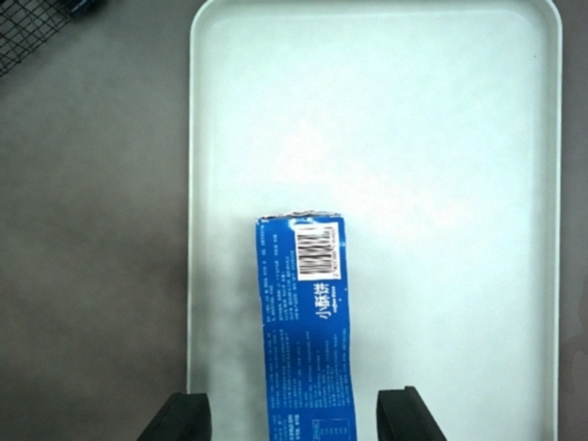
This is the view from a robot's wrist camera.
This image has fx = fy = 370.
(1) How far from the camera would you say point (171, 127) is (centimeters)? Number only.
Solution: 29.1
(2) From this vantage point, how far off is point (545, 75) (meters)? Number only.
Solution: 0.267
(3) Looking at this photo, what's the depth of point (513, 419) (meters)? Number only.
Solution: 0.273
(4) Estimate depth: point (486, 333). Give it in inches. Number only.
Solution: 10.8
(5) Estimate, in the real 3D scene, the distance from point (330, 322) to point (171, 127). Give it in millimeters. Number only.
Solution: 191
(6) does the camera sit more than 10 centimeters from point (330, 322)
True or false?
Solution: true
